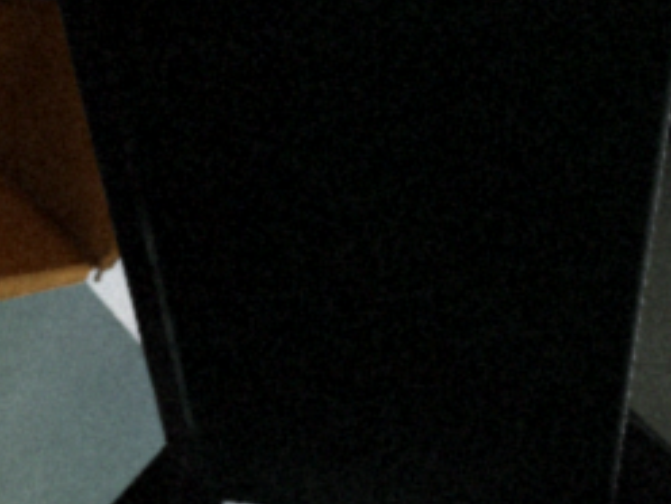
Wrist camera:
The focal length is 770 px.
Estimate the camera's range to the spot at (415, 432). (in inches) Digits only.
2.6
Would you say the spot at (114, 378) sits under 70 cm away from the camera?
yes
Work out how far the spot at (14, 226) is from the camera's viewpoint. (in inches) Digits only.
13.5
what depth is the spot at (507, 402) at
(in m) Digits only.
0.064
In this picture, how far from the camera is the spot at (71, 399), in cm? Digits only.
54.9
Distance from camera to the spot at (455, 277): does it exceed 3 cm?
yes
